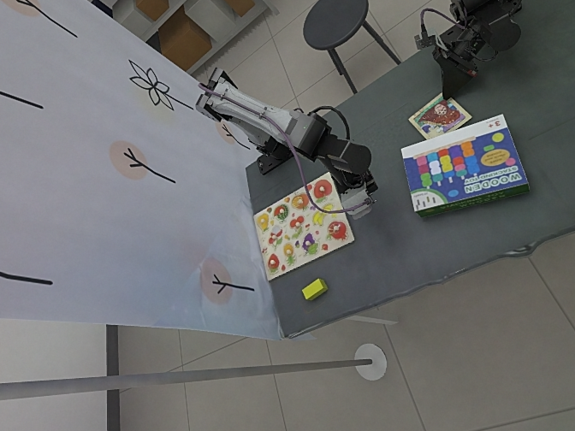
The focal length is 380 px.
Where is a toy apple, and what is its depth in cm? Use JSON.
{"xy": [323, 191], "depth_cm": 107.2}
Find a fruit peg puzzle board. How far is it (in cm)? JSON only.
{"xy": [324, 245], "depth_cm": 101.6}
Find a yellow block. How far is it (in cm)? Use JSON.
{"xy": [308, 292], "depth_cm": 97.6}
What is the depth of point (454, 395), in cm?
136.8
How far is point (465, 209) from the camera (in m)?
0.847
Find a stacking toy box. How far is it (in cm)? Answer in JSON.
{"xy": [480, 154], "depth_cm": 81.0}
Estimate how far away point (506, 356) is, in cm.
131.7
